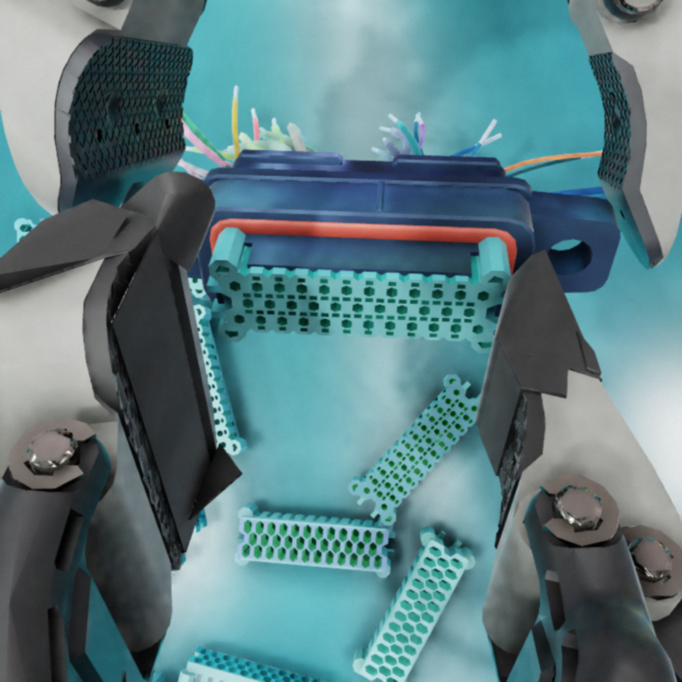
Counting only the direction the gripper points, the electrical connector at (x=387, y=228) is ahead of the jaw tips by 0.7 cm.
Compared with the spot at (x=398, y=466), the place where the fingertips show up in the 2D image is higher.
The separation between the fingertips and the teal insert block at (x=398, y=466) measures 12.0 cm.
